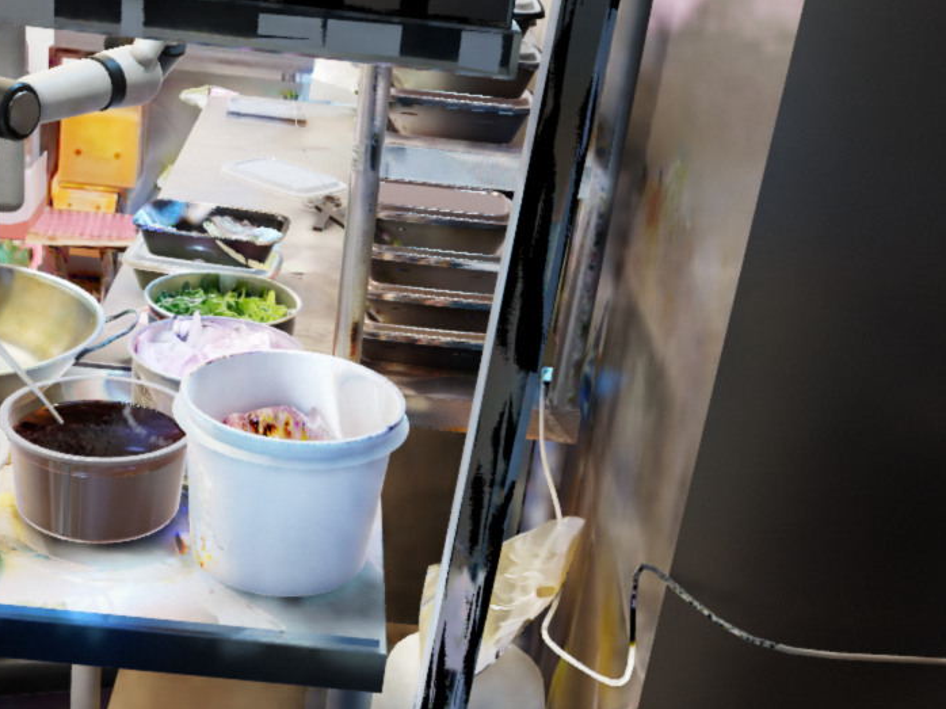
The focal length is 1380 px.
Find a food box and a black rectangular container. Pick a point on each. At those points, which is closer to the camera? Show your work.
Food box: at (451, 122), depth ≈ 152.0 cm
Black rectangular container: at (160, 237), depth ≈ 176.8 cm
Comparison: 152.0 < 176.8
Closer: food box
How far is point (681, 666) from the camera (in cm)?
126.8
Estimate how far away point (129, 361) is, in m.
1.601
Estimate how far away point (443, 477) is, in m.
2.147
